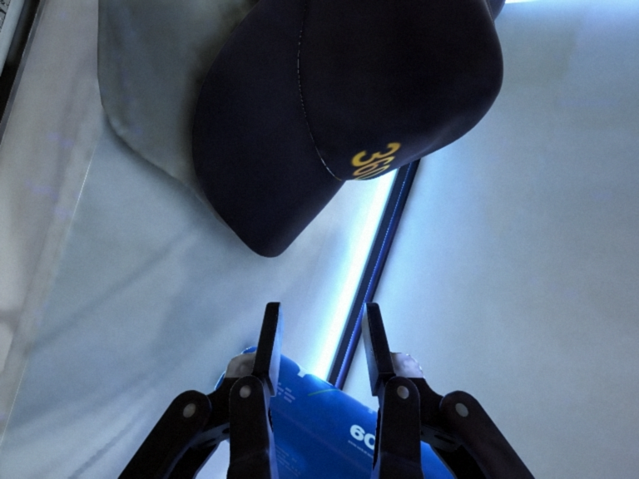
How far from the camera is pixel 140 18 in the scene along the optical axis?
0.267ft

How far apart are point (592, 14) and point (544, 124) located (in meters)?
0.189

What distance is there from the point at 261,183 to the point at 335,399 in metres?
0.164

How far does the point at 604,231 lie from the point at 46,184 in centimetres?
60.1

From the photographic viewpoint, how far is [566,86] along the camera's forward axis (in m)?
0.387

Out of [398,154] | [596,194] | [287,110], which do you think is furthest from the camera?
[596,194]

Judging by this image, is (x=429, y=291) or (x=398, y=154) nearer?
(x=398, y=154)

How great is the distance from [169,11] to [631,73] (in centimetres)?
61.0

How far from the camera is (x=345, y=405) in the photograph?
175 mm

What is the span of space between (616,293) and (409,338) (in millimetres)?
285

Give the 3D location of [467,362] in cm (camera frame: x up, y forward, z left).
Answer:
(-20.0, 38.7, -23.9)

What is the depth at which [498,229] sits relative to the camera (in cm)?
39.4

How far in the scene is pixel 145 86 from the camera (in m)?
0.089

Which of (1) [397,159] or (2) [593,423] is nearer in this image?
(1) [397,159]

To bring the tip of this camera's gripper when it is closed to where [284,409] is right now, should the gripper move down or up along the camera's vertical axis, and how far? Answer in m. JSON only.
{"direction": "down", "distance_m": 0.080}

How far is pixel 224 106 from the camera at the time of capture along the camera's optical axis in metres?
0.101

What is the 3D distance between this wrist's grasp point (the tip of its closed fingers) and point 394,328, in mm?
358

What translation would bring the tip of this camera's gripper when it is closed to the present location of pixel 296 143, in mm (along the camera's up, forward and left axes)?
(90, -7, 14)

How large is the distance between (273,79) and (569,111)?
518 mm

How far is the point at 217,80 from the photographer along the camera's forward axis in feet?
0.317

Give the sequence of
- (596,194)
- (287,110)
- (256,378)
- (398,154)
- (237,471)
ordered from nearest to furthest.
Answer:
(237,471), (256,378), (287,110), (398,154), (596,194)

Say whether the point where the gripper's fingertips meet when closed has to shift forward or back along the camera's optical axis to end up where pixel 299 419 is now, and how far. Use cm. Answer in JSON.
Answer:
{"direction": "forward", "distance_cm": 3.1}

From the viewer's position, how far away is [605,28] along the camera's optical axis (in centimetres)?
37.8

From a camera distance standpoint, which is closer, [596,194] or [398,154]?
[398,154]

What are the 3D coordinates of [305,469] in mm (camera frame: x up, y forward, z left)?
(-144, 149, 9)

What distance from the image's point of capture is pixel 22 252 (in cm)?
13.7

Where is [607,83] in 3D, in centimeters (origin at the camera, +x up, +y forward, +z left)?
(23.9, 36.7, -44.2)
